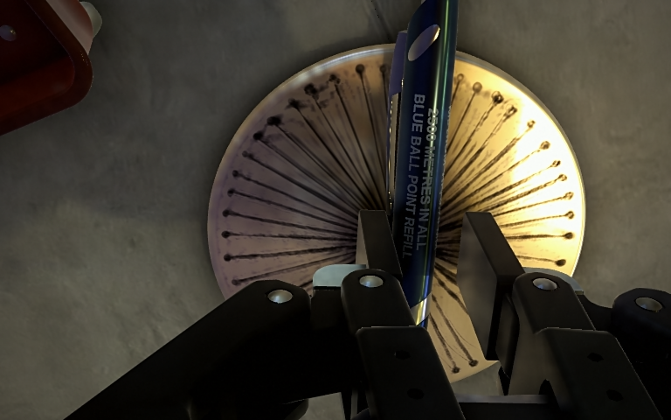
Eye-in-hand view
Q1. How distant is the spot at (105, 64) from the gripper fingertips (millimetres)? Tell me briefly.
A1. About 95 mm.

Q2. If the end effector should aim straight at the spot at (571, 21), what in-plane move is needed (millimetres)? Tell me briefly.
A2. Just 37 mm right and 57 mm up.

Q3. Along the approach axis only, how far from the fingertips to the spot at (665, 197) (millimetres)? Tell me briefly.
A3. 12 mm forward.

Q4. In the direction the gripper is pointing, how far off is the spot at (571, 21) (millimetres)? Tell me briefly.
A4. It's 12 mm.

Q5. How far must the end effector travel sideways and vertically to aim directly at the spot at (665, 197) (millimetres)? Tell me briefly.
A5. Slide 70 mm right and 8 mm up.

